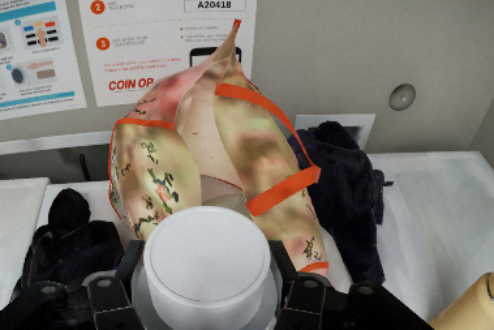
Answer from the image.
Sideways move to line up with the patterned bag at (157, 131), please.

2.8 in left

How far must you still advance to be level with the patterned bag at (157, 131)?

14.7 in

